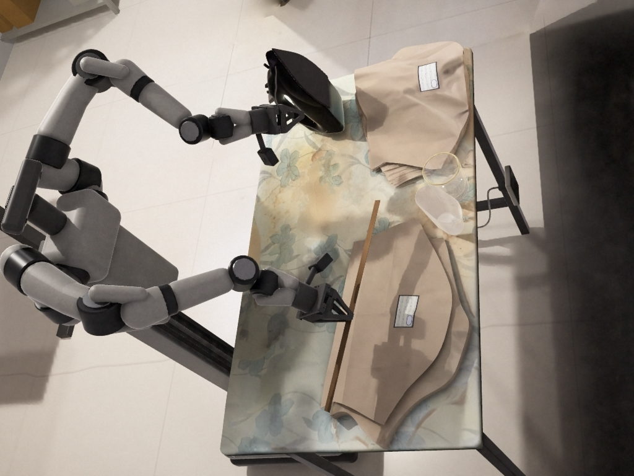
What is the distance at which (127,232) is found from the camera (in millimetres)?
1839

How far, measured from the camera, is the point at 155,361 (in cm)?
315.5

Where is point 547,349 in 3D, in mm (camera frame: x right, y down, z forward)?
(759, 369, 2424)

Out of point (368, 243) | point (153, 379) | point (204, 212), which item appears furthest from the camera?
point (204, 212)

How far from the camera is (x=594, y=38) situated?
115.84 inches

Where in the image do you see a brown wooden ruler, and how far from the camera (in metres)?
(356,292), 1.614 metres

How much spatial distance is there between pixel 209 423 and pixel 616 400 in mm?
1495

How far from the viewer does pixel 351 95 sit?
2099 millimetres

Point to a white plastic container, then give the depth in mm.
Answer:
(431, 194), 1713 mm

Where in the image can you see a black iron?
[309, 95]

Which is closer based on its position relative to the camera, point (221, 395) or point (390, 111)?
point (390, 111)

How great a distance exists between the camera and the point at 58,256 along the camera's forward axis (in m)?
1.633

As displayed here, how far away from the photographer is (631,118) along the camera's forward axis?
8.842 feet

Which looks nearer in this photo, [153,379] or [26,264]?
[26,264]

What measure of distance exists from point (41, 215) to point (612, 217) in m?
1.875

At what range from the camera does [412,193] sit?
6.028 feet

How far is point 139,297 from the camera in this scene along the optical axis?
1.406m

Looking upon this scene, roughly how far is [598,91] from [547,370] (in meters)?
1.127

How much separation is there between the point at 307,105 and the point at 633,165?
1327mm

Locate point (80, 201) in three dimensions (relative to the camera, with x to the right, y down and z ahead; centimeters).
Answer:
(-54.3, -8.5, 168.8)
